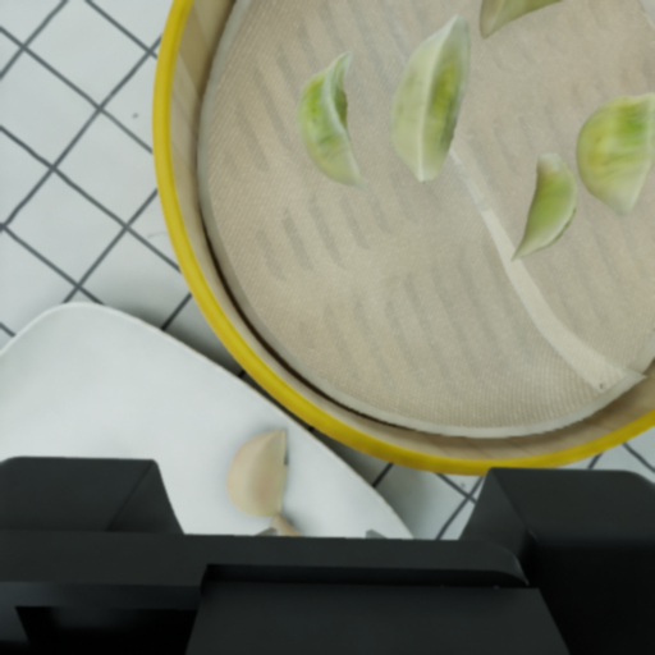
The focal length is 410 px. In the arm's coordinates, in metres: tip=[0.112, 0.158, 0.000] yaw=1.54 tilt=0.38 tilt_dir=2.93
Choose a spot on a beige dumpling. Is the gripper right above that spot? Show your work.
Beige dumpling: pixel (257, 466)
Where the gripper would land: (314, 471)
Offset right in the image ~ -0.028 m
Offset up in the image ~ 0.009 m
Image right, in the arm's axes = (cos(yaw), sin(yaw)) = (cos(1.54), sin(1.54)) = (0.031, 1.000)
Image up, in the arm's axes = (-sin(yaw), cos(yaw)) = (-1.000, 0.031)
Move = offset right * image right + offset up * image up = -0.028 * (0.031, 1.000) + 0.009 * (-1.000, 0.031) = (-0.010, -0.028) m
Target = tip + move = (0.112, 0.158) + (-0.010, -0.028) = (0.102, 0.130) m
Length of the move = sqrt((-0.010)**2 + (-0.028)**2) = 0.030 m
Lined up (within 0.02 m)? 0.030 >= 0.02, so no
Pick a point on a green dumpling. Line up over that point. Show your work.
Green dumpling: pixel (426, 85)
Where the gripper would land: (314, 471)
Offset right in the image ~ 0.041 m
Offset up in the image ~ 0.177 m
Image right, in the arm's axes = (cos(yaw), sin(yaw)) = (cos(1.54), sin(1.54)) = (0.031, 1.000)
Image up, in the arm's axes = (-sin(yaw), cos(yaw)) = (-1.000, 0.031)
Move = offset right * image right + offset up * image up = 0.041 * (0.031, 1.000) + 0.177 * (-1.000, 0.031) = (-0.176, 0.046) m
Target = tip + move = (0.112, 0.158) + (-0.176, 0.046) = (-0.064, 0.204) m
Length of the move = sqrt((-0.176)**2 + 0.046**2) = 0.182 m
Lined up before moving (within 0.02 m)? 0.182 >= 0.02, so no
